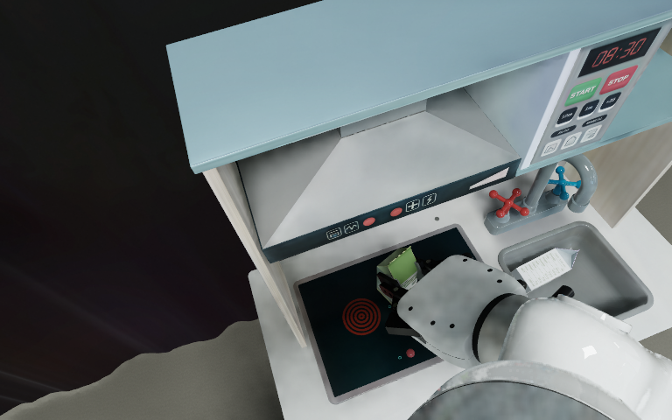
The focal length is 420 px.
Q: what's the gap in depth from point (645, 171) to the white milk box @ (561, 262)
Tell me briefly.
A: The white milk box @ (561, 262) sits 3.3 inches further back.
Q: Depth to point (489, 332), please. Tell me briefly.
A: Looks like 13.9 inches.
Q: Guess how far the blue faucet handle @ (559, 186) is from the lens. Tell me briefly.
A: Close to 24.0 inches.
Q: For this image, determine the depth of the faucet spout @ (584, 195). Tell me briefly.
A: About 20.1 inches from the camera.
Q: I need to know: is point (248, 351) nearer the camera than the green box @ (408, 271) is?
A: No
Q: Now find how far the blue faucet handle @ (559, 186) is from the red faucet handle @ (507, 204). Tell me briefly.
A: Around 3.4 inches.
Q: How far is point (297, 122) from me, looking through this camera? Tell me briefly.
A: Maybe 10.0 inches.
